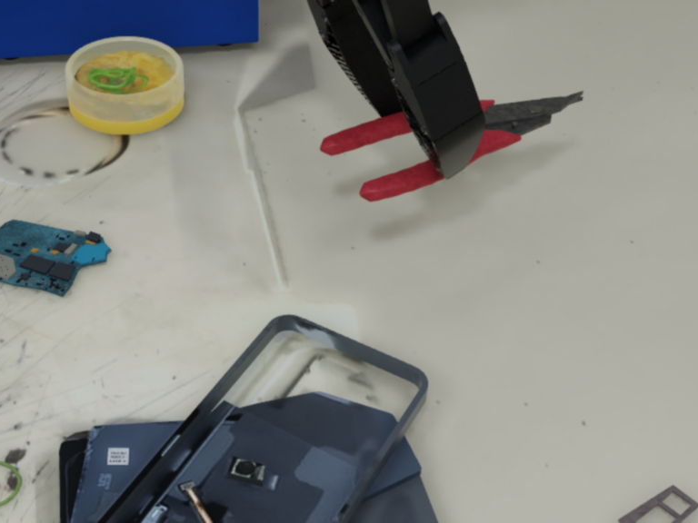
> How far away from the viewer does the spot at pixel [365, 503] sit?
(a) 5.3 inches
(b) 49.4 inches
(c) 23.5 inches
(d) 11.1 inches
(c)
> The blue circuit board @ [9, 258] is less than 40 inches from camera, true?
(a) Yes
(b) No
(a)
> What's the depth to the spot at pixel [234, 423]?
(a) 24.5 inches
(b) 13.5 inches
(a)
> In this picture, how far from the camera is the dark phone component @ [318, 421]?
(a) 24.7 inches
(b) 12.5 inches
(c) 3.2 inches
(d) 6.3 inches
(a)
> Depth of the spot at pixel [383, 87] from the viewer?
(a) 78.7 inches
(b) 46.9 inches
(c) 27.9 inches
(c)
